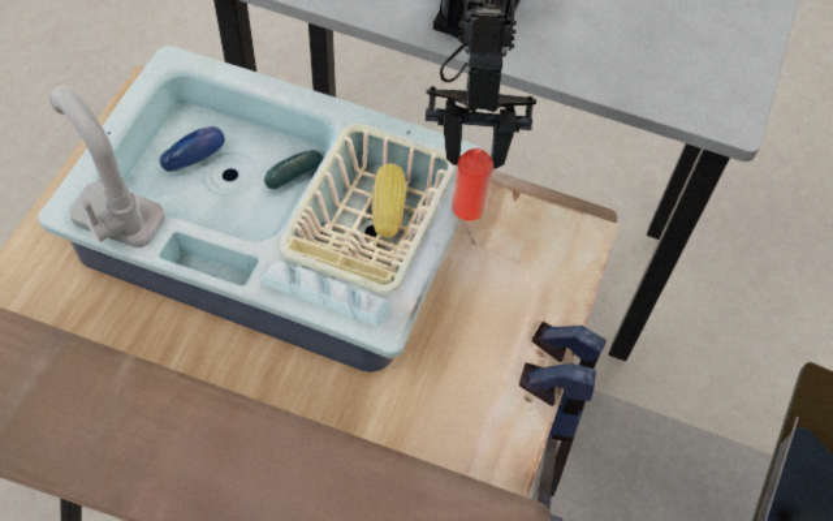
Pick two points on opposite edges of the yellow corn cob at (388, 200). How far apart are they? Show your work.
True span ≈ 3.5 cm
Opposite edges: (372, 198), (404, 202)
Span in the image = √((404 − 372)² + (202 − 198)²) = 32 px
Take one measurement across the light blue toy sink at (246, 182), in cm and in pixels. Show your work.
True span ≈ 27.1 cm
Opposite edges: (199, 309), (284, 81)
Span in the image = √((284 − 199)² + (309 − 81)²) = 243 px
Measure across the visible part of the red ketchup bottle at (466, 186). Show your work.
True span ≈ 3.4 cm
Opposite edges: (454, 184), (489, 191)
Span in the image = √((489 − 454)² + (191 − 184)²) = 36 px
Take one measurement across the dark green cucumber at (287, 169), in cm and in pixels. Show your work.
True span ≈ 7.0 cm
Opposite edges: (264, 182), (321, 153)
Span in the image = √((321 − 264)² + (182 − 153)²) = 64 px
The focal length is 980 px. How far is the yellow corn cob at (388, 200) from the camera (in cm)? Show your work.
Distance = focal length × true span / span in the image = 980 × 3.5 / 32 = 107.2 cm
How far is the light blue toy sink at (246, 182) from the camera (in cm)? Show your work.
Distance = focal length × true span / span in the image = 980 × 27.1 / 243 = 109.3 cm
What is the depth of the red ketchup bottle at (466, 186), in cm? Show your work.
Distance = focal length × true span / span in the image = 980 × 3.4 / 36 = 92.6 cm
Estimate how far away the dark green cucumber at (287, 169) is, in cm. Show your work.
Distance = focal length × true span / span in the image = 980 × 7.0 / 64 = 107.2 cm
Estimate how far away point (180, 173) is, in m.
1.083
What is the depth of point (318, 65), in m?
1.899
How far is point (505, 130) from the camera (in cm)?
91.6
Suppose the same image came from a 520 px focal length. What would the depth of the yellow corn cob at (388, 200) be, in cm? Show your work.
Distance = focal length × true span / span in the image = 520 × 3.5 / 32 = 56.9 cm
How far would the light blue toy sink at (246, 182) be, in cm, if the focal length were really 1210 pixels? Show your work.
Distance = focal length × true span / span in the image = 1210 × 27.1 / 243 = 134.9 cm
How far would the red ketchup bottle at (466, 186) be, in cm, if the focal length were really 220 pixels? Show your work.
Distance = focal length × true span / span in the image = 220 × 3.4 / 36 = 20.8 cm
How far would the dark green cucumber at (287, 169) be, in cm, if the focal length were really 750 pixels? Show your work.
Distance = focal length × true span / span in the image = 750 × 7.0 / 64 = 82.0 cm
